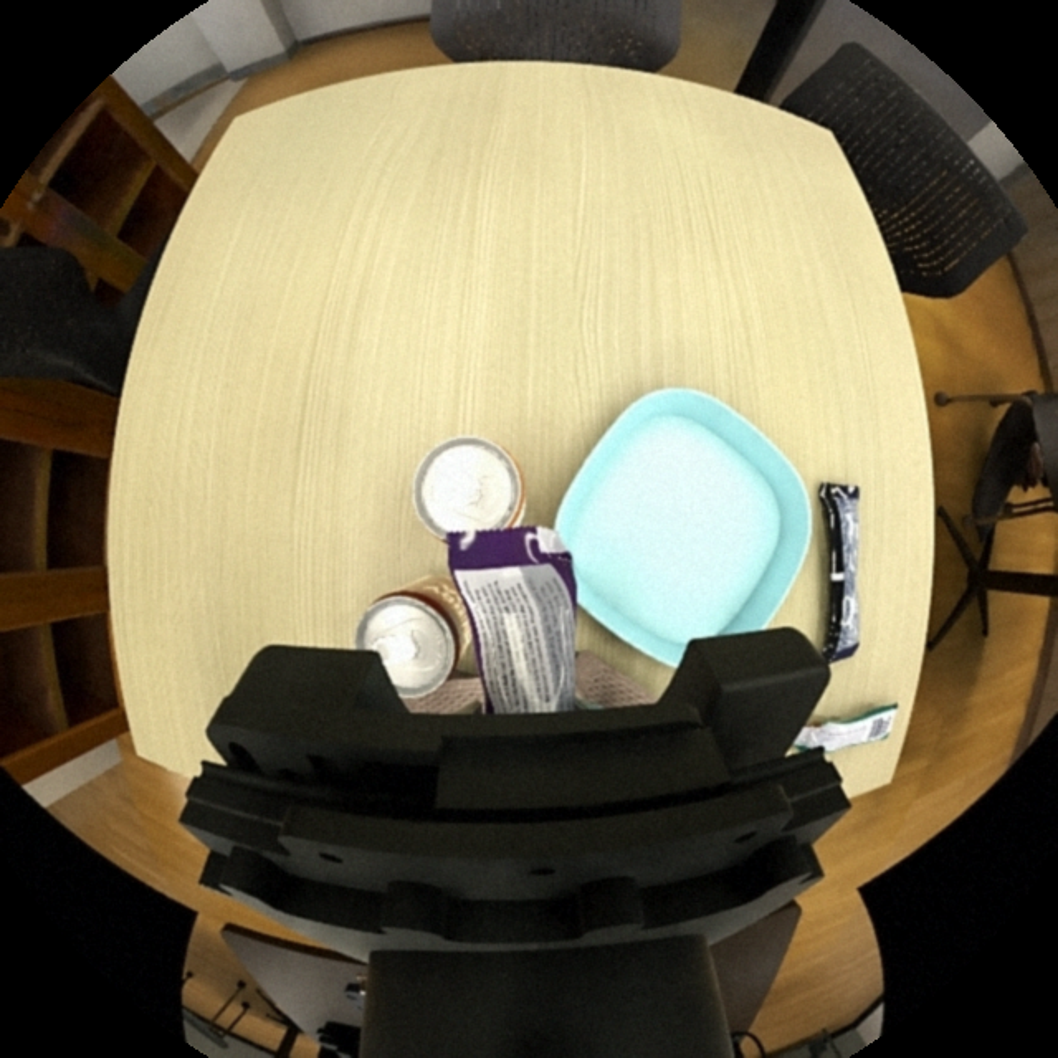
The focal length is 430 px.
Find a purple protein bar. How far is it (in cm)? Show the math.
Position in the image: (506, 586)
Opposite edges: (469, 623), (576, 616)
Size in pixels = √((576 − 469)² + (623 − 616)²) = 107 px
Physical size ≈ 3.7 cm
Depth = focal length × physical size / size in pixels = 430 × 3.7 / 107 = 14.9 cm
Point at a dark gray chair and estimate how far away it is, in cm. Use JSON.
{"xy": [900, 260], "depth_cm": 47.0}
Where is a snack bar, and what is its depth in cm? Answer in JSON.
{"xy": [830, 498], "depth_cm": 30.2}
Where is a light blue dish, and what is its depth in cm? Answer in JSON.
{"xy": [681, 543], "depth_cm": 30.6}
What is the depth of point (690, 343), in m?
0.313
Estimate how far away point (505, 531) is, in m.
0.152
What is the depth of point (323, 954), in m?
0.223
